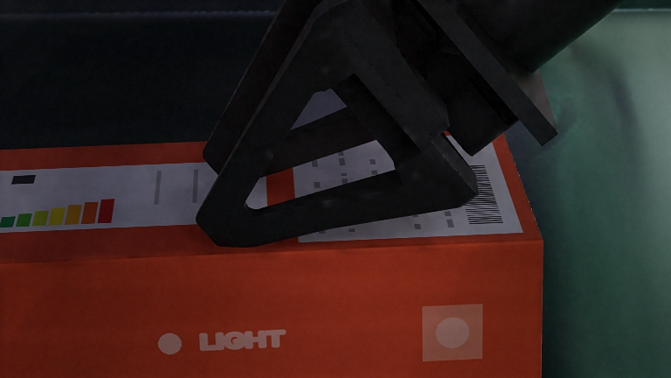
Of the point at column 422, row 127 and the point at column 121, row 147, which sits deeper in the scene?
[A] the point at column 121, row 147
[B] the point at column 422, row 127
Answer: A
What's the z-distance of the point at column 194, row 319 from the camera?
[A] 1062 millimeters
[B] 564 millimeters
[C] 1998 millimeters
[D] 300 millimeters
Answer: B
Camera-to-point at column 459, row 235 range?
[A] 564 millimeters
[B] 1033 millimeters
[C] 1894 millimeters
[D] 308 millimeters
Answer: A
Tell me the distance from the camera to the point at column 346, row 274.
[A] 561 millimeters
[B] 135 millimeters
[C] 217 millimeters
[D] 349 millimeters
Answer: A
